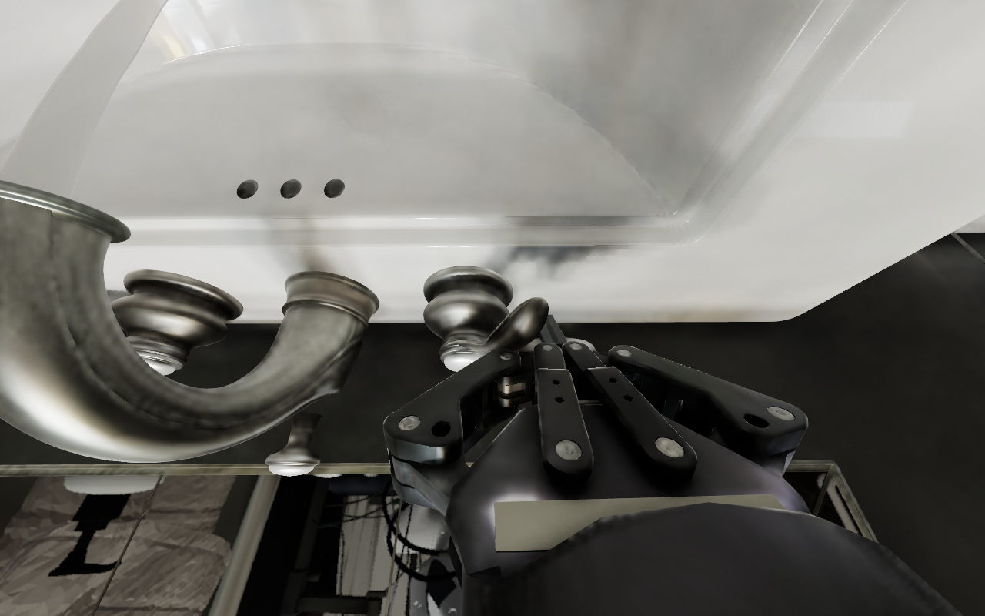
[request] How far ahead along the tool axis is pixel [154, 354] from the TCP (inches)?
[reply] 0.4in
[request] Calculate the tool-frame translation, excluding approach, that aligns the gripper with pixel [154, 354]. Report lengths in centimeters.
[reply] left by 24.0cm and down by 2.0cm
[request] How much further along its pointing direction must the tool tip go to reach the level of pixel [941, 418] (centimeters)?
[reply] 1.5cm
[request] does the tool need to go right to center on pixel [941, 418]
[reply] yep
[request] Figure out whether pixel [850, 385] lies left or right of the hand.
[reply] right
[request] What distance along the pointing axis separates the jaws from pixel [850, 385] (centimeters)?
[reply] 3.6cm
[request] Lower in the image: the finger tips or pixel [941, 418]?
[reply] pixel [941, 418]
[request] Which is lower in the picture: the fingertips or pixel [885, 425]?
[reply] pixel [885, 425]
